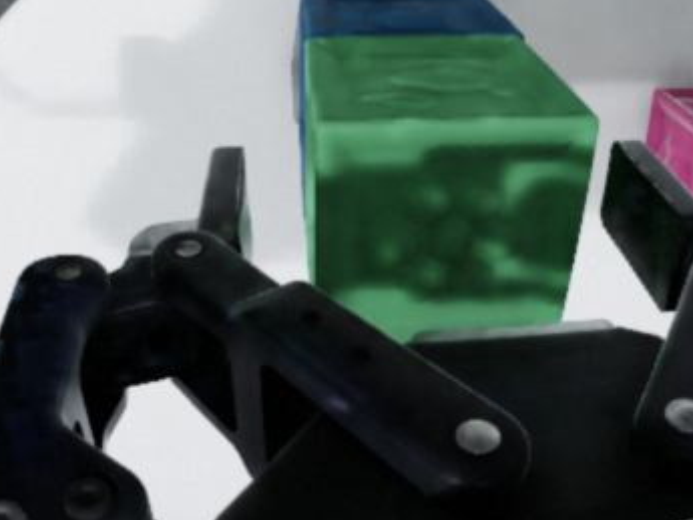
Looking at this photo, what's the depth of the blue cube at (430,13)? 7.7 inches or so.
From where this photo was taken, how far away is the spot at (73,131)? Roughly 11.6 inches.
How far away does the spot at (575,85) sit from the point where this was shot? I'd say 12.0 inches.
Looking at this photo, what's the depth of the spot at (378,9)? It's about 7.8 inches away.
distance from camera to the spot at (189,197)? The depth is 12.5 inches.
